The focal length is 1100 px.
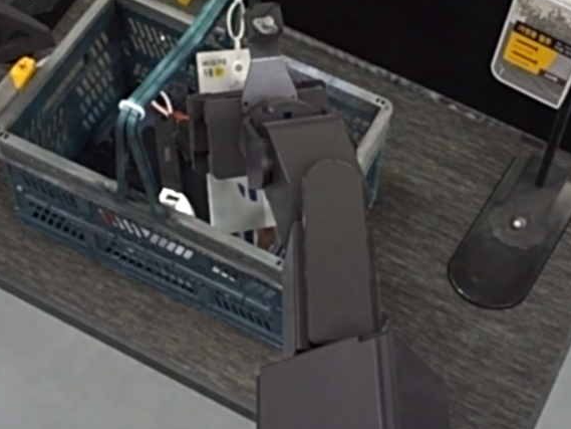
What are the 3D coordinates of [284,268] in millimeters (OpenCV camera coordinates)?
(-1, 38, 776)

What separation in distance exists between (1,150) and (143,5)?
7.69 inches

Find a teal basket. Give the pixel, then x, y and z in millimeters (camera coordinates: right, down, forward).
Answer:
[50, 207], at (-217, -6, 1012)

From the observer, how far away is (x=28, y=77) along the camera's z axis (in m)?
1.146

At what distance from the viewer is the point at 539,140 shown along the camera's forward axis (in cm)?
113.9

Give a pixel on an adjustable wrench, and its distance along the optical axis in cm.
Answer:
[171, 181], 106.6 cm

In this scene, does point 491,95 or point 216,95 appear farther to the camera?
point 491,95

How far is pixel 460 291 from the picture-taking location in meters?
1.045

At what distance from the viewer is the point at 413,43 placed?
1.127 meters

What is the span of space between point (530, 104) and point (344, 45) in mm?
213

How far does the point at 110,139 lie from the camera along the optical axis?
3.697ft

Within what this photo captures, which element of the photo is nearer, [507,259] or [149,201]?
[149,201]

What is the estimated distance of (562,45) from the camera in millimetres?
798

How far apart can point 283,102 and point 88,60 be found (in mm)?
285

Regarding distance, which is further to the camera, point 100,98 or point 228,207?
point 100,98

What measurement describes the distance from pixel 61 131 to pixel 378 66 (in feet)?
1.147

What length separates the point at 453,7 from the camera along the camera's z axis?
1.059 m

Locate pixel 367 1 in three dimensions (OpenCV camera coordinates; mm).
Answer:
(84, -216, 1114)

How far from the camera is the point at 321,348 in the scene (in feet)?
2.213
